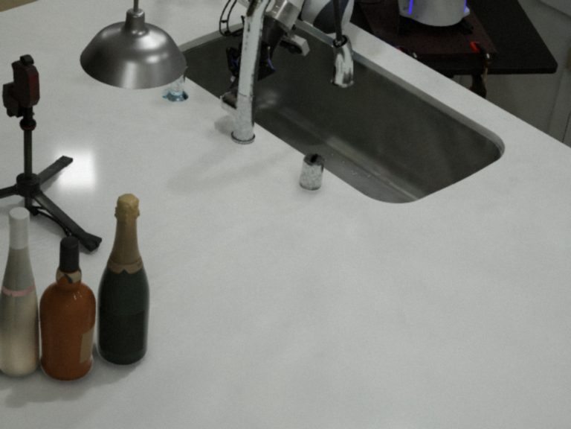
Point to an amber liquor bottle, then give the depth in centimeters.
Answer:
(62, 332), 225.0 centimeters

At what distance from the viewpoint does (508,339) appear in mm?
2519

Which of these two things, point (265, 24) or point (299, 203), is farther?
point (265, 24)

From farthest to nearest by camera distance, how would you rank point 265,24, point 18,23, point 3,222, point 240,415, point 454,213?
1. point 18,23
2. point 265,24
3. point 454,213
4. point 3,222
5. point 240,415

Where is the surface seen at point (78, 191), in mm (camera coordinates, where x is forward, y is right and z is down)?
(2750, -401, -44)

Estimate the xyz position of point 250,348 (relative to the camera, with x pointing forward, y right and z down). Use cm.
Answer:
(243.0, -6.0, 22.8)

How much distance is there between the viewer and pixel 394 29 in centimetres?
369.0

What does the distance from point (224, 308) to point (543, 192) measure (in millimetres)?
786

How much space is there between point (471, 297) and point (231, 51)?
2.709 feet

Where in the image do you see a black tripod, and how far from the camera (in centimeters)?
[27,89], 251.8 centimeters

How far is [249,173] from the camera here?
112.62 inches

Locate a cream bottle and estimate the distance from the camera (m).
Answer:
[21,362], 2.293 m

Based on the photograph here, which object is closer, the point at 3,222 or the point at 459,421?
the point at 459,421

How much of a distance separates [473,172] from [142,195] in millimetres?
806

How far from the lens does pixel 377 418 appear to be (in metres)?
2.320

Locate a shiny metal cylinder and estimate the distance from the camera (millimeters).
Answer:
(314, 162), 2797 millimeters

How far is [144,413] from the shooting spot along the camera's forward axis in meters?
2.275

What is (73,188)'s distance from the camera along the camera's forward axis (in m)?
2.758

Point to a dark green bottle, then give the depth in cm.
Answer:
[124,289], 226.8 cm

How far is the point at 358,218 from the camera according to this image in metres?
2.773

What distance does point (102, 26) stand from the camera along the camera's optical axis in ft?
10.800

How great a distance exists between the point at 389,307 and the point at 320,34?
3.356 ft
